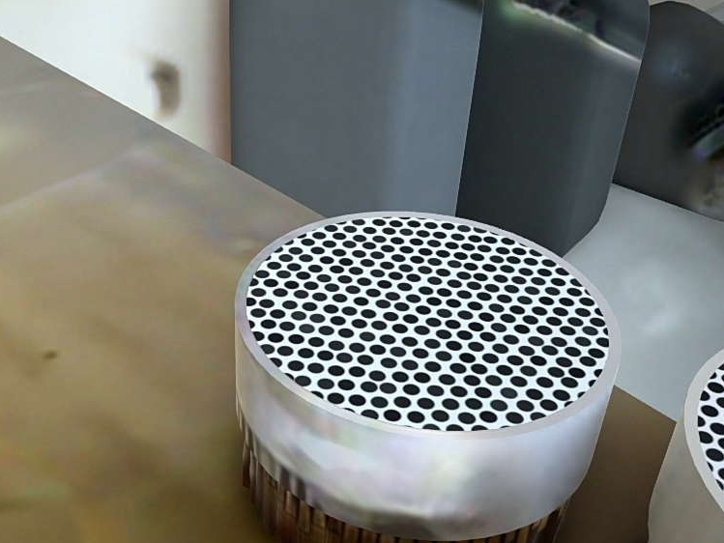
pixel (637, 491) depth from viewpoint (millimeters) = 294
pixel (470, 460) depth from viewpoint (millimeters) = 219
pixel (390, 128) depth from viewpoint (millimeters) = 1527
